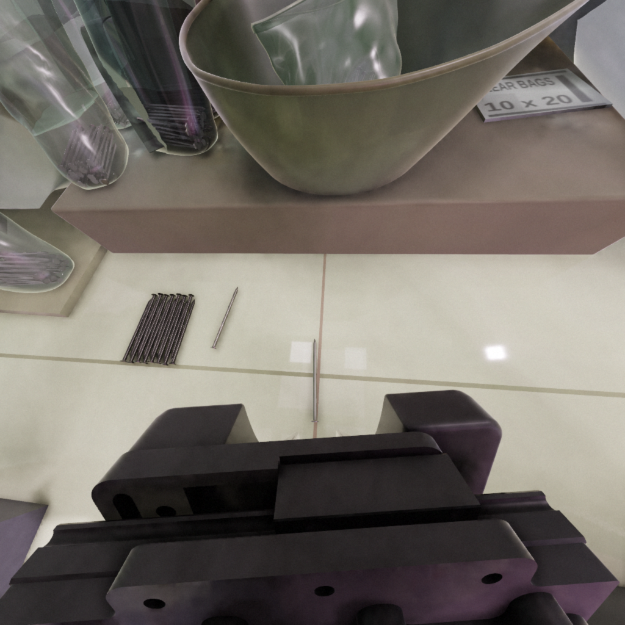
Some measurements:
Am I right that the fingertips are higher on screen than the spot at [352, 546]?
Yes.
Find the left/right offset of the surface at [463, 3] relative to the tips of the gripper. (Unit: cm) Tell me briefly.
Roughly 13.3 cm right for the surface at [463, 3].
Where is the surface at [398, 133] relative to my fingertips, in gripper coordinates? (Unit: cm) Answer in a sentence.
Move 5.0 cm right, 18.8 cm up and 4.8 cm forward.
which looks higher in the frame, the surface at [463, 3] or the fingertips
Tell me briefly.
The surface at [463, 3] is higher in the frame.
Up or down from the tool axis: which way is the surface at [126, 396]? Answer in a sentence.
Move the gripper down.
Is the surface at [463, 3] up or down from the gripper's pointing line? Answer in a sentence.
To aim directly at the surface at [463, 3], the end effector must shift, in its own frame, up.
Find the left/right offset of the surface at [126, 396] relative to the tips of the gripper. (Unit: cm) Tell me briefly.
Roughly 18.5 cm left for the surface at [126, 396].
